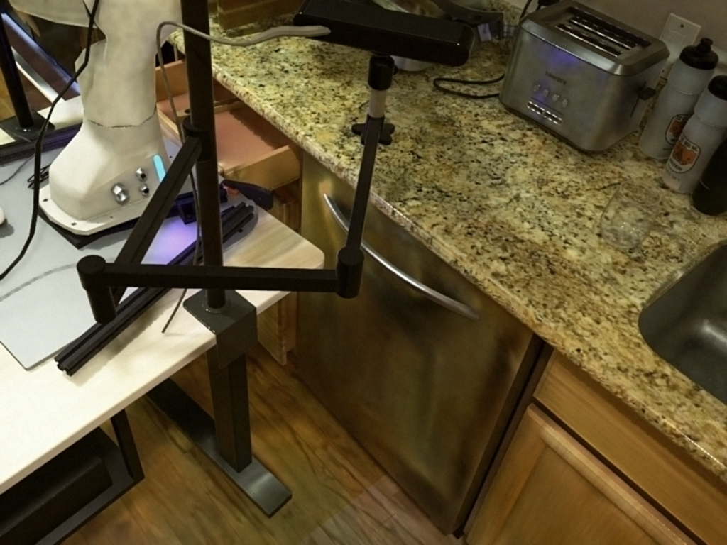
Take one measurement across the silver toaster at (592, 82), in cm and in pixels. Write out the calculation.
Actual span ~ 29.4 cm
Endpoints: (512, 45), (646, 107)
Span in pixels = sqrt((646 - 512)**2 + (107 - 45)**2) = 148 px
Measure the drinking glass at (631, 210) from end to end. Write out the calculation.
Actual span ~ 11.7 cm
Endpoints: (614, 246), (646, 183)
Span in pixels = sqrt((646 - 614)**2 + (246 - 183)**2) = 71 px
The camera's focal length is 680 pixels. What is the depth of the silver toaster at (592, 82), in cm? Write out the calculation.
Depth = focal length * actual span / span in pixels = 680 * 29.4 / 148 = 135.1 cm
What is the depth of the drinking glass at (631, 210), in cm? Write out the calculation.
Depth = focal length * actual span / span in pixels = 680 * 11.7 / 71 = 112.1 cm
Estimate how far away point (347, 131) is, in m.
1.350
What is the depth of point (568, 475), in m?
1.202
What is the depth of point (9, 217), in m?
1.104
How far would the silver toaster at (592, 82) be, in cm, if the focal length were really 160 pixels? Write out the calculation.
Depth = focal length * actual span / span in pixels = 160 * 29.4 / 148 = 31.8 cm
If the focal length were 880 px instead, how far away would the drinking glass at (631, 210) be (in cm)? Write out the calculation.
Depth = focal length * actual span / span in pixels = 880 * 11.7 / 71 = 145.0 cm
